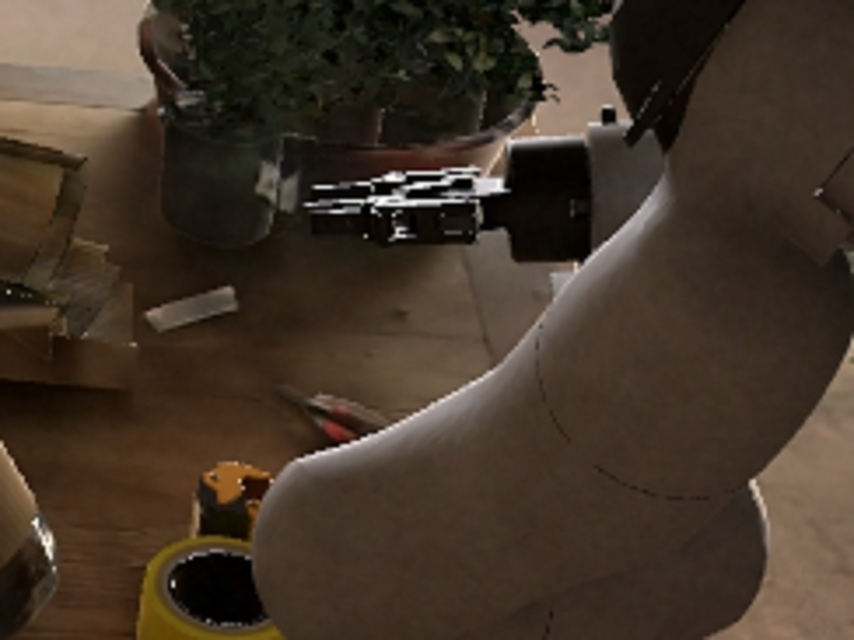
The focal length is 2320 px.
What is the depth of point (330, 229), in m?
1.37
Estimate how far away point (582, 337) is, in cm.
91.2
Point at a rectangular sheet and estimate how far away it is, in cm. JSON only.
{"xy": [43, 274], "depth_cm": 188.6}
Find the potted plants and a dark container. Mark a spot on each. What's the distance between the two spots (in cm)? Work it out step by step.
Potted plants: pixel (334, 36), depth ≈ 190.1 cm
Dark container: pixel (236, 173), depth ≈ 192.8 cm
Offset across the image ≈ 13.5 cm
Depth offset = 192.8 - 190.1 = 2.7 cm
Total distance = √(offset across the image² + depth offset²) = √(13.5² + 2.7²) = 13.8 cm
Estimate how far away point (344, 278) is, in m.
1.97
